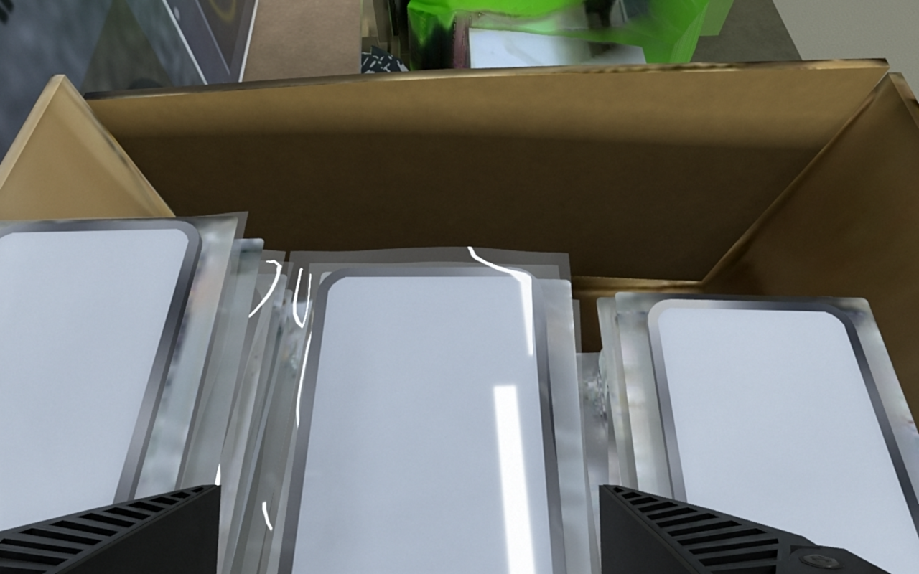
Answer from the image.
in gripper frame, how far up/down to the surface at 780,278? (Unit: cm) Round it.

9 centimeters up

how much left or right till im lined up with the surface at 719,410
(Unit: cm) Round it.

10 centimeters to the right

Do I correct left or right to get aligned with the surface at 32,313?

left

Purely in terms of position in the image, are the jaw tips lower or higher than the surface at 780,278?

lower

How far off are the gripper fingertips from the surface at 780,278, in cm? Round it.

28 centimeters

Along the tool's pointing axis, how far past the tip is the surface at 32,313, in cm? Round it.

3 centimeters

